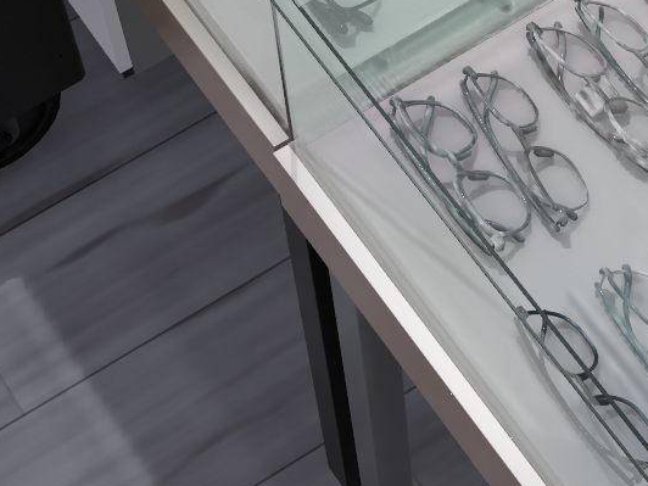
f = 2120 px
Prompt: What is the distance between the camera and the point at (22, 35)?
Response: 2.02 metres

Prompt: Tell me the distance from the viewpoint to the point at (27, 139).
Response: 2.29 metres

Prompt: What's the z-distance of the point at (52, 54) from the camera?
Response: 2.06 metres

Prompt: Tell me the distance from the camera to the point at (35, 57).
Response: 2.05 metres

